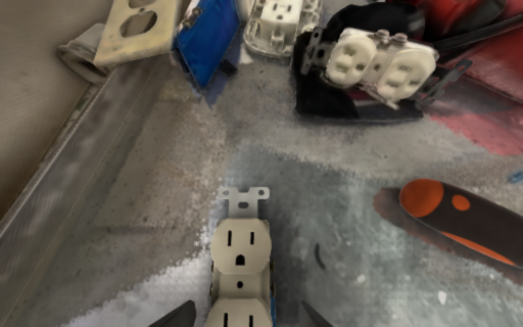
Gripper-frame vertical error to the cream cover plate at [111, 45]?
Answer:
14.2 cm up
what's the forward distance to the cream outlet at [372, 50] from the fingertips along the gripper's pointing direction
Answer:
8.2 cm
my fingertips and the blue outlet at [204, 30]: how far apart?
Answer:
18.9 cm
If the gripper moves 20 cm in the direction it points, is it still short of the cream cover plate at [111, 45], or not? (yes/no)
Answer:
no
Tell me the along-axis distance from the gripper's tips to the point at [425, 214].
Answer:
2.8 cm
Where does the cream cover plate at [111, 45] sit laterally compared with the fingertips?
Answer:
11.6 cm left
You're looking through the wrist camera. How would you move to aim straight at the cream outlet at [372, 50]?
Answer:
8.4 cm right, 13.2 cm up
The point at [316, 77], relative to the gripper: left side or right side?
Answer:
right
